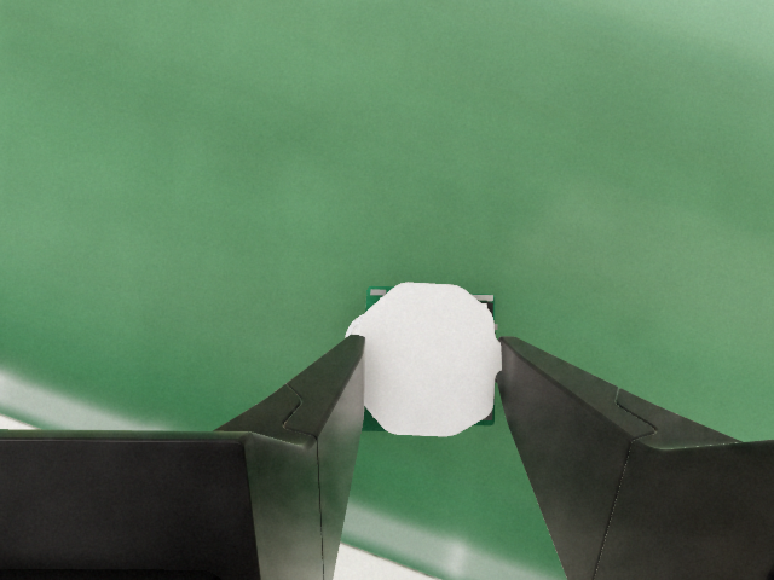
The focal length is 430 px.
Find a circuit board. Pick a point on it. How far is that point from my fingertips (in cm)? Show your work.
Where the fingertips would meet: at (423, 354), depth ≈ 11.1 cm
Circuit board: at (445, 372), depth ≈ 10.4 cm
Forward = object depth − fingertip depth = 10.4 − 11.1 = -0.7 cm
Right of the fingertips ≈ 0.5 cm
Down from the fingertips ≈ 0.3 cm
Distance = √(forward² + right² + down²) = √((-0.7)² + 0.5² + 0.3²) = 0.9 cm
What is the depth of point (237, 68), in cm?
19.3
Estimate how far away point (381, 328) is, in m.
0.106
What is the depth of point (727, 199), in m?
0.186
